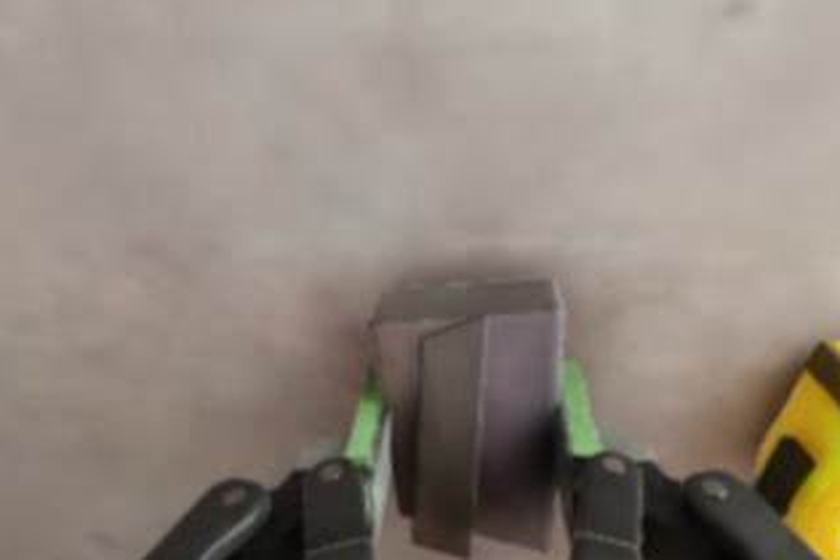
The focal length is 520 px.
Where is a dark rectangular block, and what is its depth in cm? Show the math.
Pixel: (454, 457)
Opposite edges: (463, 282), (480, 538)
Apparent span = sqrt((480 - 463)^2 + (538 - 282)^2) = 257 px
Physical span ≈ 7.2 cm
Distance = focal length * physical span / apparent span = 520 * 7.2 / 257 = 14.6 cm
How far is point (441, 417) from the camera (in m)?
0.13
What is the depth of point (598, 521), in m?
0.10
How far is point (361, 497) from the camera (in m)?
0.11
